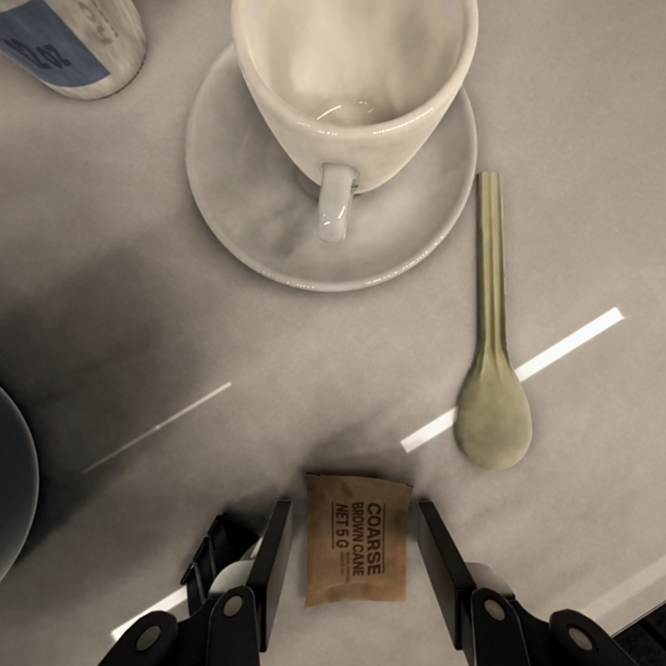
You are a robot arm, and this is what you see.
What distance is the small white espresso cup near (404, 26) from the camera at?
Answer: about 6.7 centimetres
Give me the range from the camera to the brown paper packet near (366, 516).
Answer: about 10.9 centimetres
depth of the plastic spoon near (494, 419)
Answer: about 10.1 centimetres
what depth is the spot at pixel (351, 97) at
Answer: about 9.0 centimetres
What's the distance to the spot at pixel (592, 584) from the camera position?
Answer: about 11.1 centimetres
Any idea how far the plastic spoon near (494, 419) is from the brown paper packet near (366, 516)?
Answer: about 7.3 centimetres
